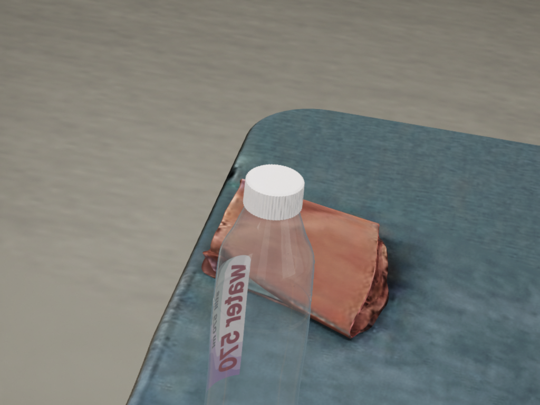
Say whether the spot at (181, 270) sits closer to the lens than the spot at (477, 233) does. Yes or no? No
Let me know the depth of the spot at (383, 403). I need it in m. Roughly is fine. 0.91 metres
Range to the spot at (453, 206)? I need it in m. Roughly is fine. 1.12 metres
Tell me the distance from the camera to the spot at (392, 160). I need it in m. Roughly is fine. 1.17 metres
How far apart are the spot at (392, 160) and the spot at (383, 403) in real space, point to point? I need it in m. Roughly is fine. 0.31 metres
Depth estimate for the spot at (167, 377), please. I need it in m. Roughly is fine. 0.91 metres
